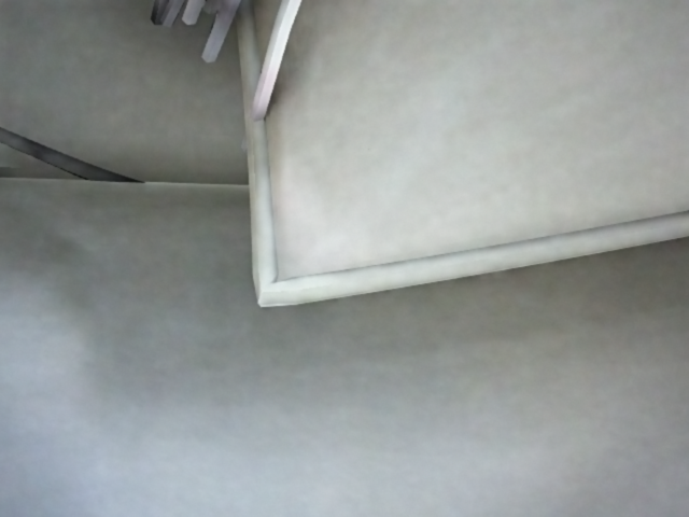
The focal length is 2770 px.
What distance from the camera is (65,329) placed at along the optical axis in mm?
672

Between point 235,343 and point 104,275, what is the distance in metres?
0.037

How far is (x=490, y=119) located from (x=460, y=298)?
8.7 cm

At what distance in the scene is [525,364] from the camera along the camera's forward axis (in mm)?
699

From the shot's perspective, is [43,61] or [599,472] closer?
[599,472]

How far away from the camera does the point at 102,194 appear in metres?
0.720

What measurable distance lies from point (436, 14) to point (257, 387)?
0.102 m

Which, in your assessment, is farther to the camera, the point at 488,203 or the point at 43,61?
the point at 43,61

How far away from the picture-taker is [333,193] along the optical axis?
2.080ft

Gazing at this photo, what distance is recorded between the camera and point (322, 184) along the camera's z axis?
25.03 inches

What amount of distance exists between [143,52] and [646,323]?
153 mm

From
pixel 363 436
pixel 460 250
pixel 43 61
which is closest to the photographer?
pixel 460 250

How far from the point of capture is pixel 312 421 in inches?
26.53

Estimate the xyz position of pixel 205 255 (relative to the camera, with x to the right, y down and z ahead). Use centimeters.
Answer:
(-3.6, -0.1, 70.6)

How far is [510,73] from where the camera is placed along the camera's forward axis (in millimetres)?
640

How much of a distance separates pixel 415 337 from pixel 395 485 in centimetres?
4.9

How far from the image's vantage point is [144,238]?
0.706 m

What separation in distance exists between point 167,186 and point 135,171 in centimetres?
1.4

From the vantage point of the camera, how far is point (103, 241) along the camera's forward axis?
2.300ft

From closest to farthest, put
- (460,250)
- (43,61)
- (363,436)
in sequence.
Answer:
1. (460,250)
2. (363,436)
3. (43,61)

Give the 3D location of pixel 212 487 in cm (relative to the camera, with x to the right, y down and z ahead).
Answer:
(-3.1, 5.3, 64.8)

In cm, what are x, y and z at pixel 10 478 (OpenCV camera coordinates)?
(-7.6, 5.0, 62.9)

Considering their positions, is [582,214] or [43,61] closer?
[582,214]
